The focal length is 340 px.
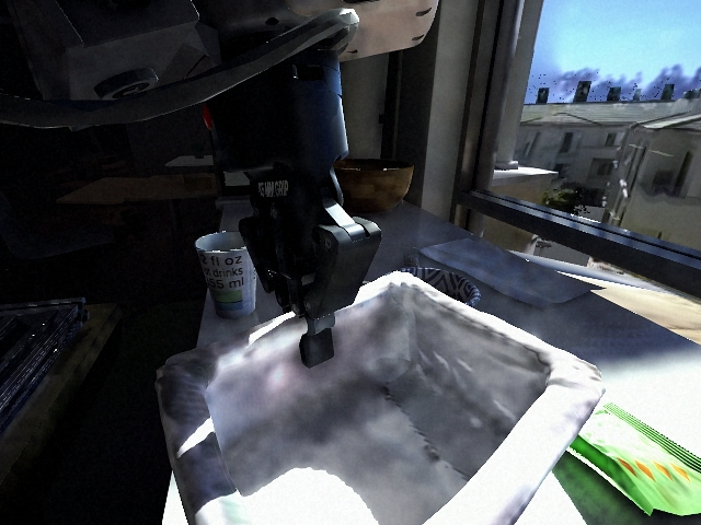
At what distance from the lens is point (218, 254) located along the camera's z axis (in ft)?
1.45

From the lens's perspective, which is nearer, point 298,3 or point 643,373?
point 298,3

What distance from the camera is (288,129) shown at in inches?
6.15

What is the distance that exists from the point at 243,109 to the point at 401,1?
8.1 centimetres

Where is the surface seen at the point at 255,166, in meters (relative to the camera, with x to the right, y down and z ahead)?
(-0.047, -0.047, 0.164)

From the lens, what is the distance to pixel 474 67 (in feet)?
3.32

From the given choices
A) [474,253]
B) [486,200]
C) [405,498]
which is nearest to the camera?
[405,498]

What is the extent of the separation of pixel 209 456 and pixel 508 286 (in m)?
0.58

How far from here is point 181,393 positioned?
0.485ft

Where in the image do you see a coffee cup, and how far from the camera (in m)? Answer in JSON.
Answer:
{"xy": [232, 301], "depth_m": 0.482}

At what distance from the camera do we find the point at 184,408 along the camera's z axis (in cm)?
14.0

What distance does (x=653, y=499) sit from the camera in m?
0.26

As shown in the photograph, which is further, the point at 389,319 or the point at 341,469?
the point at 389,319

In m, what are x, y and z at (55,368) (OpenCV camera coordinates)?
(-0.401, 0.143, 0.443)

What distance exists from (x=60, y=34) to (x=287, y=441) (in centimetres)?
20.6

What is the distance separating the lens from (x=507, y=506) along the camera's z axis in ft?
0.35

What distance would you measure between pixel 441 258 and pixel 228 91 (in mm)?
617

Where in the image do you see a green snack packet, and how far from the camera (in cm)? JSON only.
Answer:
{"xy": [625, 450], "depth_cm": 28.6}

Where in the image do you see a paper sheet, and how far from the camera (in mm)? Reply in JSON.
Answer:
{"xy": [542, 280], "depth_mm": 630}

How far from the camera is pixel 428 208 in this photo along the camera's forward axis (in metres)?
1.18
